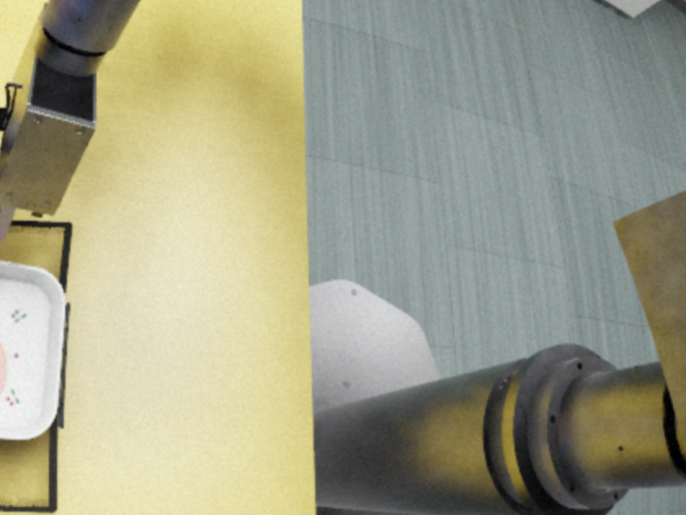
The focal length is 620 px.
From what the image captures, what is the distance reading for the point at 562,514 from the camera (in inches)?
19.00

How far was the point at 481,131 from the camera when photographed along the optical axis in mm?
2021

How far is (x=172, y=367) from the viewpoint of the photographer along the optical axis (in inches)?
23.21

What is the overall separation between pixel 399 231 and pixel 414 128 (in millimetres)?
364

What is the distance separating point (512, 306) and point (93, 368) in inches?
58.58

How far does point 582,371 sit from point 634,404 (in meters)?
0.09

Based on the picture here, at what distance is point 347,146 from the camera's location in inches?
68.56

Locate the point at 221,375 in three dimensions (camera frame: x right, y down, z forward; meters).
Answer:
(-0.122, 0.116, 0.610)

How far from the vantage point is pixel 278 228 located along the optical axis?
2.275 feet

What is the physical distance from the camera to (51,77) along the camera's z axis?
1.118 feet

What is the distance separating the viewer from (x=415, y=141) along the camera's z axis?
1.87 metres

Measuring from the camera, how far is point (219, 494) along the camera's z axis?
568 millimetres

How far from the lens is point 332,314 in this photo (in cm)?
112.4

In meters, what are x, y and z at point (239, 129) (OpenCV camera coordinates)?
(-0.118, -0.150, 0.712)

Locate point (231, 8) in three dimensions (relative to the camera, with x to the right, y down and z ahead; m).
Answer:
(-0.141, -0.328, 0.768)
